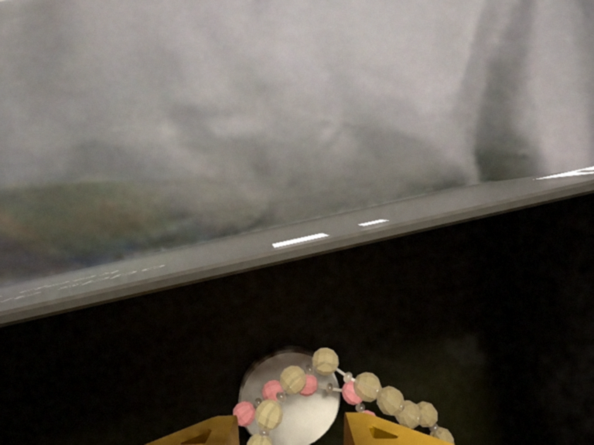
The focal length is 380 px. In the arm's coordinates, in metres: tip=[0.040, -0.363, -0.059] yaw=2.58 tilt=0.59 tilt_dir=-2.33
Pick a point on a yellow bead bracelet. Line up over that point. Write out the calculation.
Yellow bead bracelet: at (418, 414)
Where the gripper would land: (278, 402)
Gap right in the picture ≈ 0.040 m
Gap up in the picture ≈ -0.003 m
Picture right, in the arm's axes = (cos(yaw), sin(yaw)) = (cos(2.58), sin(2.58)) = (-0.846, 0.533)
Picture up, in the arm's axes = (-sin(yaw), cos(yaw)) = (-0.533, -0.846)
Move = gap right × picture right + gap up × picture up = 0.040 × (-0.846, 0.533) + (-0.003) × (-0.533, -0.846) = (-0.032, 0.024) m
Target = tip + move = (0.040, -0.363) + (-0.032, 0.024) = (0.008, -0.339) m
Length of the move = √((-0.032)² + 0.024²) = 0.040 m
Lined up already (within 0.02 m)? 0.040 ≥ 0.02, so no
